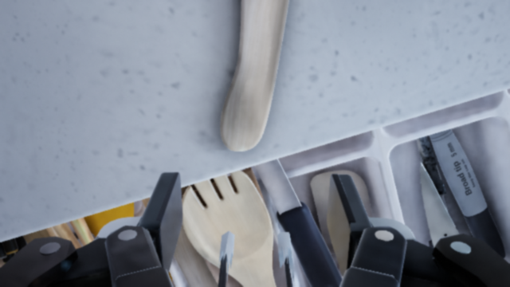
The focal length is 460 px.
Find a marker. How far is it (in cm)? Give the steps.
Location: (469, 206)
Edge pixels: (445, 178), (470, 166)
Size in the image = sqrt((470 - 445)^2 + (178 - 166)^2) = 28 px
True size ≈ 2.2 cm
Depth = focal length * true size / size in the image = 460 * 2.2 / 28 = 36.1 cm
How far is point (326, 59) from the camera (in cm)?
22.0
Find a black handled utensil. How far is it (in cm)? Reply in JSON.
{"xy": [296, 223], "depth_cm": 36.0}
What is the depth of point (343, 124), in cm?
22.9
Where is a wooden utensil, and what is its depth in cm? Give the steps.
Location: (245, 133)
Edge pixels: (235, 70), (275, 78)
Size in the image = sqrt((275 - 235)^2 + (78 - 70)^2) = 41 px
True size ≈ 1.9 cm
Depth = focal length * true size / size in the image = 460 * 1.9 / 41 = 21.3 cm
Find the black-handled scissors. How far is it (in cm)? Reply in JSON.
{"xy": [437, 219], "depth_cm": 39.1}
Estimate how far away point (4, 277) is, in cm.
10.8
